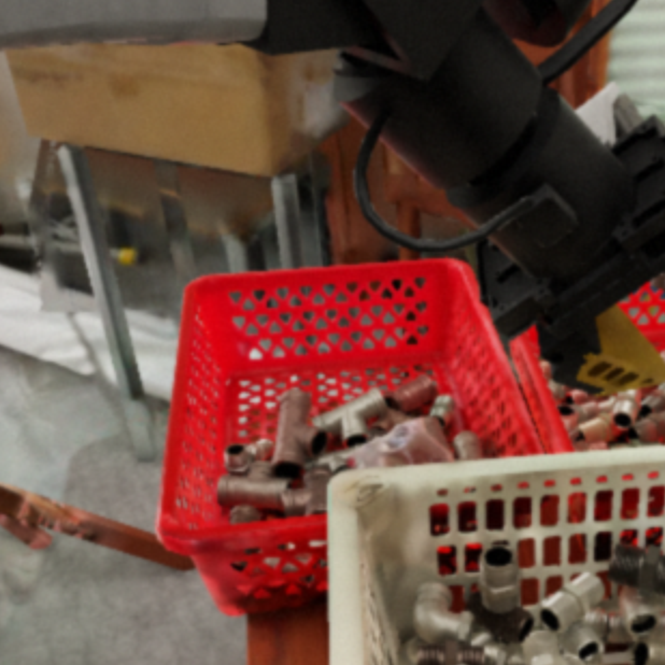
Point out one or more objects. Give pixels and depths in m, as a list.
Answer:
- red basket [442,285]: 0.862 m
- grey stand [82,184]: 1.462 m
- white basket [386,526]: 0.555 m

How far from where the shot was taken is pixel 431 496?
1.798 ft

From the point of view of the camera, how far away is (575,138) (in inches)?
13.58

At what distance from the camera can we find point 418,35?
28.7 cm

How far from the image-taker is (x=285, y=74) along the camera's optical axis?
1.313m

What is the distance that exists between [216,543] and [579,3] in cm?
36.5

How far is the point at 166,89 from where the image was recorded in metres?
1.340

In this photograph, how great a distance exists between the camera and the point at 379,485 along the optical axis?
0.546m

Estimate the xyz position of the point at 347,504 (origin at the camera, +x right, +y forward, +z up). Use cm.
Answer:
(1.0, 53.0, -9.6)

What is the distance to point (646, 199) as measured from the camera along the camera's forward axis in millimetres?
358

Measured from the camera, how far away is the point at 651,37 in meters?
1.238

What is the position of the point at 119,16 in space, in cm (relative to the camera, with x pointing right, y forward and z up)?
(-4.8, 25.0, 7.4)
